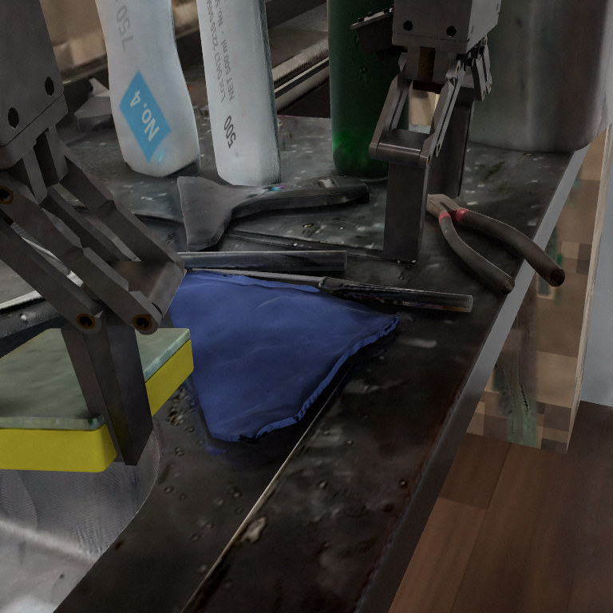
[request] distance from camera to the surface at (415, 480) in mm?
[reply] 399
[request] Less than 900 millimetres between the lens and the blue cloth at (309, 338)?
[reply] yes
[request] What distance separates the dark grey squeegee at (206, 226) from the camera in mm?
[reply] 650
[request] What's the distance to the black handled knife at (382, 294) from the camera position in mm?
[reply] 542
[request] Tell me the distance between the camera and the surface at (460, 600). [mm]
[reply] 1443
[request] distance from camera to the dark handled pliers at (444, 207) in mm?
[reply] 653
